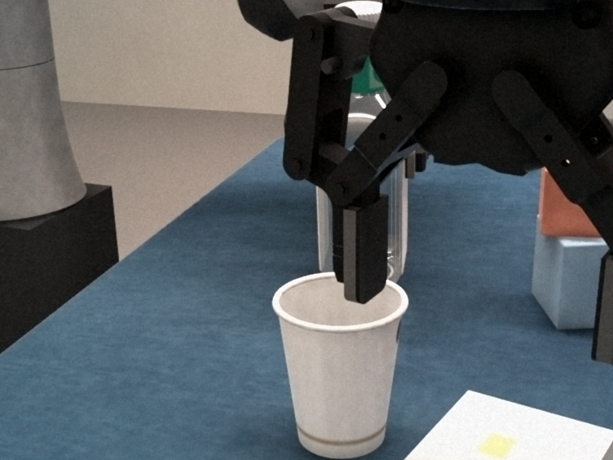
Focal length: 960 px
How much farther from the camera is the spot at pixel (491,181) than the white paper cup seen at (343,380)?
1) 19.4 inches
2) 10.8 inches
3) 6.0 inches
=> 1
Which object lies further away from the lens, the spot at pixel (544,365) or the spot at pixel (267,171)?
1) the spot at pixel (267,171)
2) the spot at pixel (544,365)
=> 1
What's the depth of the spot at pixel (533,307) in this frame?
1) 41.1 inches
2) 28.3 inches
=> 2
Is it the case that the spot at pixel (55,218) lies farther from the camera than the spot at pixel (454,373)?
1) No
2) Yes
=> 2
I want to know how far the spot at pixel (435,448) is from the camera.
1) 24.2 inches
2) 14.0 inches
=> 2
